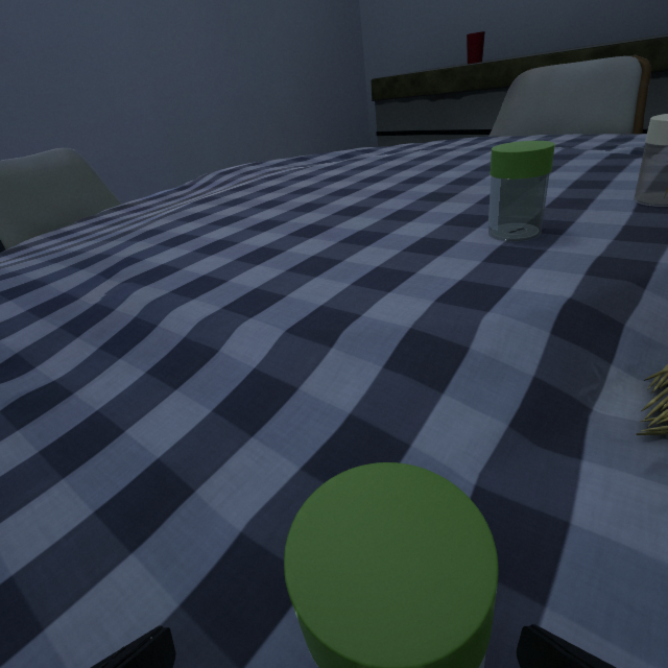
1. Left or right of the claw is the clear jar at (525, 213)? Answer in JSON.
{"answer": "right"}
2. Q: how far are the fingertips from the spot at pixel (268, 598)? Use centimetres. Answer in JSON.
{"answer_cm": 8}
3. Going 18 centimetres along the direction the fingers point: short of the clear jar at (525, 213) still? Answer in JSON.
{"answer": true}
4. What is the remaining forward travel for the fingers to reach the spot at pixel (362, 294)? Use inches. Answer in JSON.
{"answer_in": 10}
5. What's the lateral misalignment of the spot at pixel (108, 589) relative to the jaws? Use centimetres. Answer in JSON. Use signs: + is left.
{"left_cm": 10}
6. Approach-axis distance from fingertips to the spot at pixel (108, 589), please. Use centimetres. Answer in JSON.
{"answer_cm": 6}
